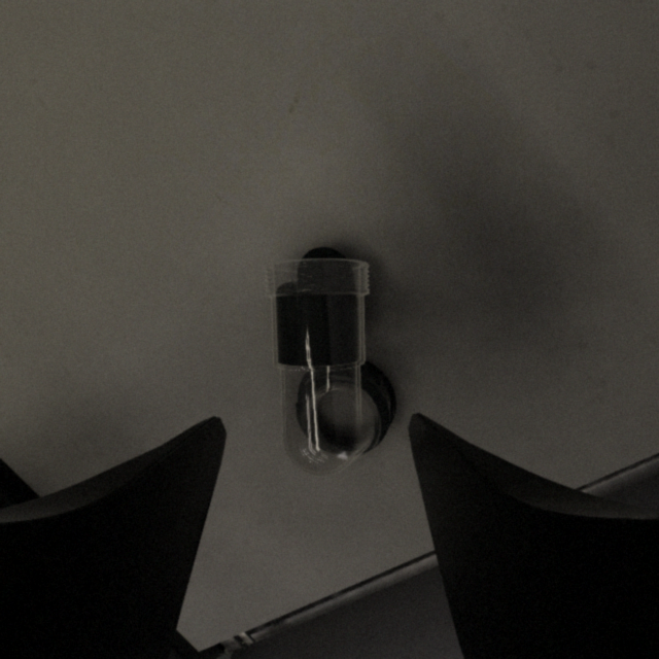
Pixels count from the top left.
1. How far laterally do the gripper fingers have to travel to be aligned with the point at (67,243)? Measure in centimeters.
18.1 centimeters left to line up with the point at (67,243).
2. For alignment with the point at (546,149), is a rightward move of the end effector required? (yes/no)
yes
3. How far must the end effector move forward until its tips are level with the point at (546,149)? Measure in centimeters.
11.2 centimeters.
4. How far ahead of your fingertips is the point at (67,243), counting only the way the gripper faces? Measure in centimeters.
Close to 15.0 centimeters.
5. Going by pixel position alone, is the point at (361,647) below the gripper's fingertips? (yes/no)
Yes.
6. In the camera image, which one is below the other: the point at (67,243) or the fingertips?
In the camera image, the fingertips are below the point at (67,243).
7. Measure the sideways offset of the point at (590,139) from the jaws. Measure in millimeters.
For the point at (590,139): 139 millimeters right.
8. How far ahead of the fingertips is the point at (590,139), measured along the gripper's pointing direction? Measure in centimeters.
11.0 centimeters along the approach axis.
